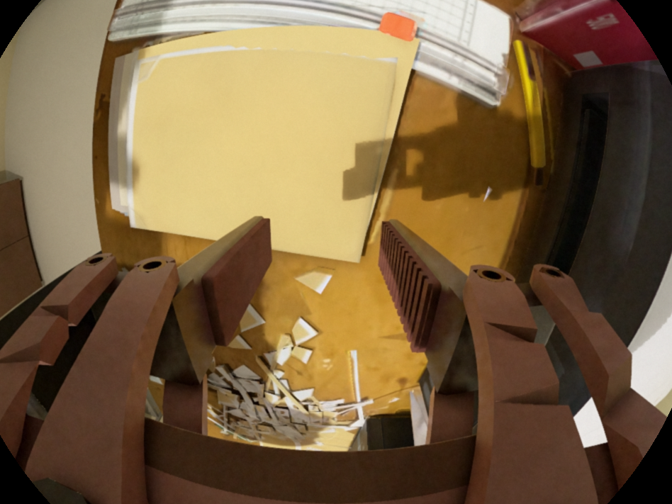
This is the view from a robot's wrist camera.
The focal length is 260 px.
From where the picture was taken, the paper offcut at 322,274 is about 21.5 cm away.
The camera's distance to the yellow cardstock sheet at 259,126 comes out to 16.1 cm.
The yellow utility knife at 539,152 lies at roughly 16.0 cm from the camera.
Weighing the yellow card at 264,40 against pixel 237,290 for camera distance, the nearer is pixel 237,290.
Measured in 3D, the distance from the yellow card at 264,40 to the yellow utility knife at 539,152 is 22.9 cm.
